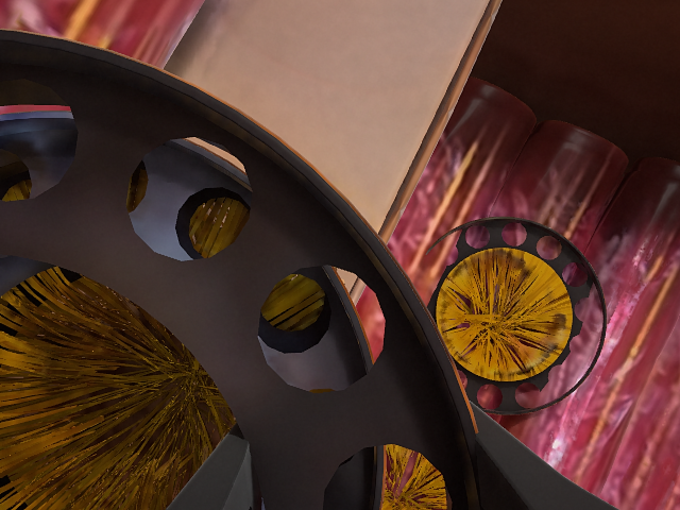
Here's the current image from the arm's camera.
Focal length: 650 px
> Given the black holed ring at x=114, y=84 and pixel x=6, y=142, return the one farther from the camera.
Pixel x=6, y=142
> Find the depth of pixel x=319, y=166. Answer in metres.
About 0.334 m
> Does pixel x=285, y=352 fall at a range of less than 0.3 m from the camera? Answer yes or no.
Yes
